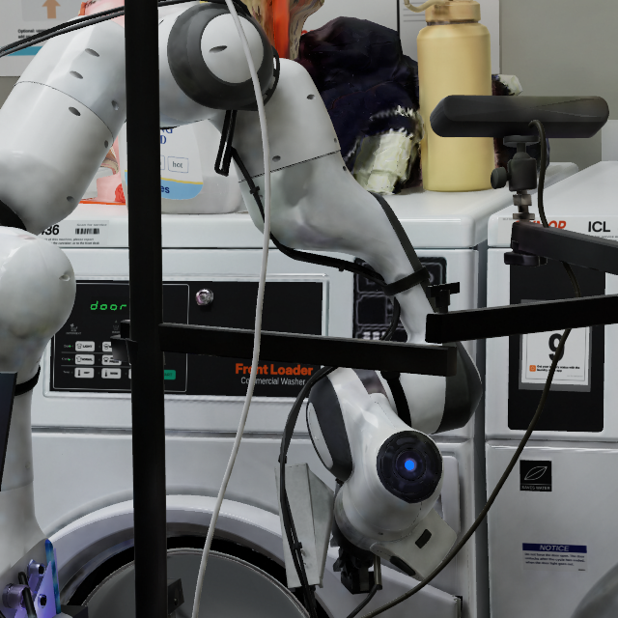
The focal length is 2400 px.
[request] depth of point (299, 316)
1: 1.33 meters 2: 2.76 meters
[reply] 2
[request] Taking point (259, 67) as the closer one, how much farther is point (517, 14)?
1: 0.64 meters 2: 1.94 meters 3: 0.37 meters 4: 1.11 meters
[reply] 4
[request] what is distance of point (486, 495) to the camera
1: 1.37 meters 2: 2.79 meters
[reply] 2
